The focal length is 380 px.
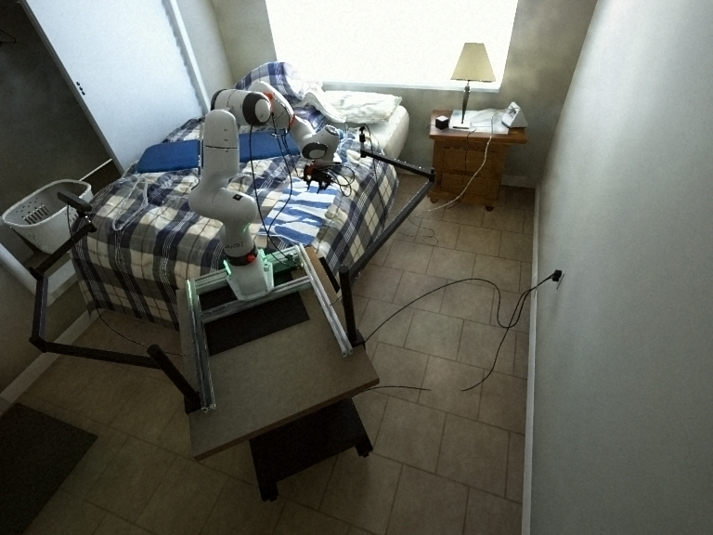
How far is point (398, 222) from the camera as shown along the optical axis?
4.130 ft

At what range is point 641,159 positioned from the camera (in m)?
1.109

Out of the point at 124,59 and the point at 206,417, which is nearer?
the point at 206,417

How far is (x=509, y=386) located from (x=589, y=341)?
806mm

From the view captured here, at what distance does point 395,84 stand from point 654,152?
2286 mm

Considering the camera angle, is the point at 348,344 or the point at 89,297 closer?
the point at 348,344

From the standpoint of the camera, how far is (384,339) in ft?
7.226

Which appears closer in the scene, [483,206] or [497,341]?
[497,341]

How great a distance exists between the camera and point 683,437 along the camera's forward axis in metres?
0.676

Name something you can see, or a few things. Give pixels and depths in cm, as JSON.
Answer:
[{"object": "blue ironing board", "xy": [178, 156], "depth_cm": 241.8}, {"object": "black mat", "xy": [238, 330], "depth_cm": 138.1}, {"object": "iron", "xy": [514, 122], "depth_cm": 252.4}, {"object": "white pillow", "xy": [359, 108], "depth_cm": 264.9}, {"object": "lamp", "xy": [468, 67], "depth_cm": 228.0}]

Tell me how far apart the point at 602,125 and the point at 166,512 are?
250.8 centimetres

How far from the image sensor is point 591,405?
3.643ft

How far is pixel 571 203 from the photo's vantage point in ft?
6.072

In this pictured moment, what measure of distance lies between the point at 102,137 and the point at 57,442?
1750mm

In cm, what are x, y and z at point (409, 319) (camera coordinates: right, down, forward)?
(32.4, 31.9, 228.8)

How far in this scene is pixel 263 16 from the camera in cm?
285.6

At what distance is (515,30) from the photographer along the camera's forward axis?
8.013 ft

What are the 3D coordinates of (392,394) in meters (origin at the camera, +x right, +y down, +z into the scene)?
(0.187, 0.662, 1.965)
